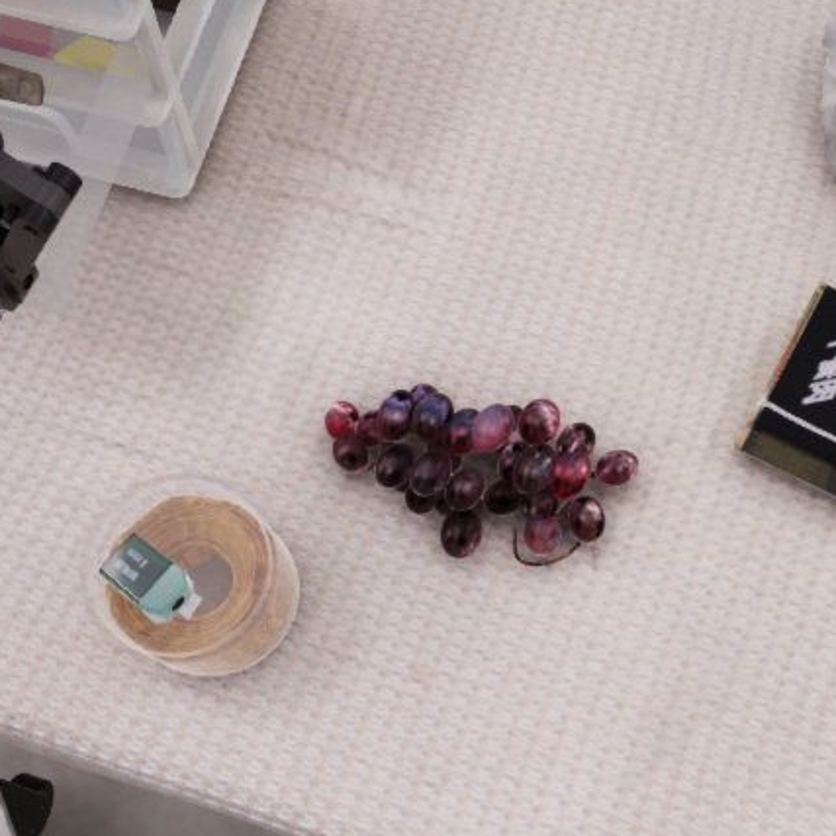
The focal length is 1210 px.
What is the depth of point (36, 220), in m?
0.40
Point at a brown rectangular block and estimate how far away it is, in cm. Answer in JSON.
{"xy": [2, 85], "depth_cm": 60.7}
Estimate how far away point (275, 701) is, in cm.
59.5
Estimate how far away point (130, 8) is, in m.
0.55
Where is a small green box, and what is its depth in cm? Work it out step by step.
Location: (134, 553)
Edges: (119, 592), (153, 548)
Span in the image = √((153 - 119)² + (592 - 548)²) = 56 px
Physical span ≈ 2.4 cm
Depth = focal length × physical span / span in the image = 1210 × 2.4 / 56 = 51.9 cm
